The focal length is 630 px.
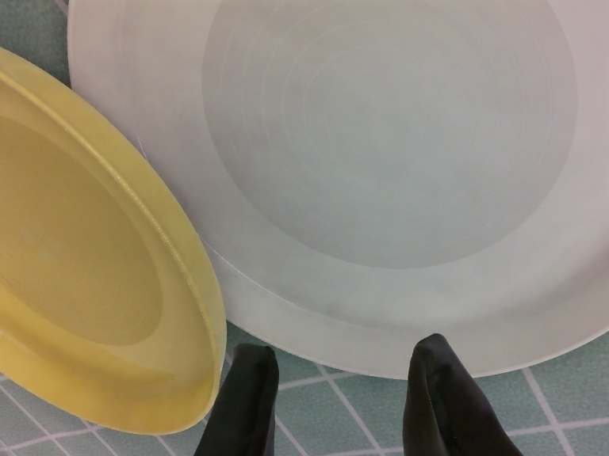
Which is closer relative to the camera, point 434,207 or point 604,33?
point 604,33

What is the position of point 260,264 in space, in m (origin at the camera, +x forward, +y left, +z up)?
(0.235, 0.016, -0.014)

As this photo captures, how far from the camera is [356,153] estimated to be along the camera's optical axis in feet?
0.647

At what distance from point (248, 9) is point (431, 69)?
55mm

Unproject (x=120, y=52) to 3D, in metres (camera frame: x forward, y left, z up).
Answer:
(0.199, 0.058, 0.056)

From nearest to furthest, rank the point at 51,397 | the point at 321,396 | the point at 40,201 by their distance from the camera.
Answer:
the point at 40,201 → the point at 321,396 → the point at 51,397

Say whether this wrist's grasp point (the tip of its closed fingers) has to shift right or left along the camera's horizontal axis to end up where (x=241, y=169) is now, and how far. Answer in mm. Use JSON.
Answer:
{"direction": "left", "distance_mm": 28}

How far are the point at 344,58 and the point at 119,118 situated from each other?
8.0 cm

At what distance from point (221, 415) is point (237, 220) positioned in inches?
5.76

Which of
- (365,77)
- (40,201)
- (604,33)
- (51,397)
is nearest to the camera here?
(604,33)

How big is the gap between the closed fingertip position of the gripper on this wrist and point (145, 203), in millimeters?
90

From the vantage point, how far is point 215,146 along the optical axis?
8.33 inches

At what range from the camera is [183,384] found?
10.29 inches

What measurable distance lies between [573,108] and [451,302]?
3.12 inches

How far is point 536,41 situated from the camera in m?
0.164

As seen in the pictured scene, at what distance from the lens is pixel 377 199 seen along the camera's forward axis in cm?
20.4

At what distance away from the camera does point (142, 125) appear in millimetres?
214

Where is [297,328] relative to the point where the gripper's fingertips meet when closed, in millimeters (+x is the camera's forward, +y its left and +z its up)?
(128, 9, -13)

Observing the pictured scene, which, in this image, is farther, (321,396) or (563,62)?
(321,396)

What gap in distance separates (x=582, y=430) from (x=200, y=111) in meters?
0.185

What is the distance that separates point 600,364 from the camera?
22.0 cm

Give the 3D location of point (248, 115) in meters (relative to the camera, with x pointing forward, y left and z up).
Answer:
(0.201, 0.018, 0.036)

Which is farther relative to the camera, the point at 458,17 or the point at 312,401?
the point at 312,401

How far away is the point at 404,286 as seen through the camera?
0.221m

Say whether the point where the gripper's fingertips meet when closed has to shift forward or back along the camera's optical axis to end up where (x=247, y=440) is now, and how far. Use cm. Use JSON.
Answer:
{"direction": "back", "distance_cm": 2.6}

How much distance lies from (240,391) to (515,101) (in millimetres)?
123

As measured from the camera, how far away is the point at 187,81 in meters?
0.201
